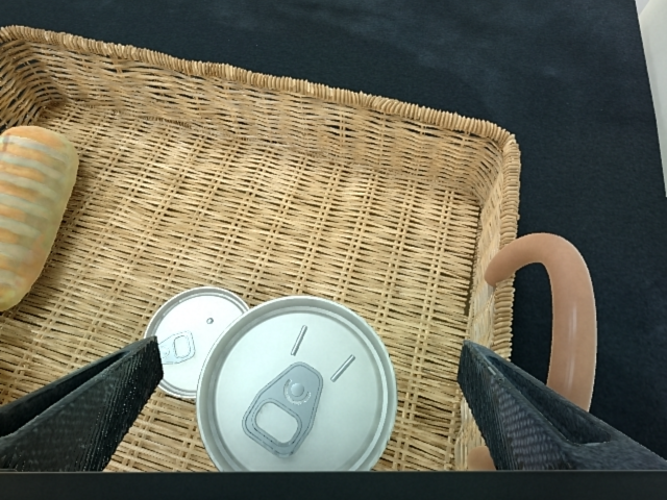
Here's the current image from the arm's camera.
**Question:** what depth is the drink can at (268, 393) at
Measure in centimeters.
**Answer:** 11.1 centimeters

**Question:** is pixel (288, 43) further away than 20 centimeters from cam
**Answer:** yes

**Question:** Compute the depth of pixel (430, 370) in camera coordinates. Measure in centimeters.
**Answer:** 25.2 centimeters

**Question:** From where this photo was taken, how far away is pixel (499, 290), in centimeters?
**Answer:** 21.3 centimeters

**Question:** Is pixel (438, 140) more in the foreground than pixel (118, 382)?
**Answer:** no

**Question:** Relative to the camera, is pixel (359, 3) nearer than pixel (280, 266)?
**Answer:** no

